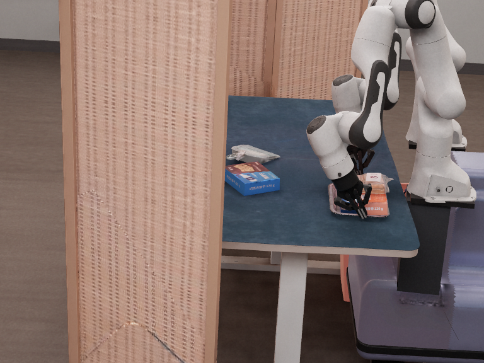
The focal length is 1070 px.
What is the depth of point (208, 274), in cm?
283.7
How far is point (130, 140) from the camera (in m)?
2.840
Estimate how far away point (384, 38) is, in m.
3.114
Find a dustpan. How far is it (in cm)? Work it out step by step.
Pixel: (246, 152)
Edge pixels: (231, 151), (275, 158)
Span in pixels = √((275 − 231)² + (158 − 151)²) = 45 px
Actual span ≈ 15.5 cm
Distance = focal length × actual span / span in pixels = 1070 × 15.5 / 45 = 368.6 cm
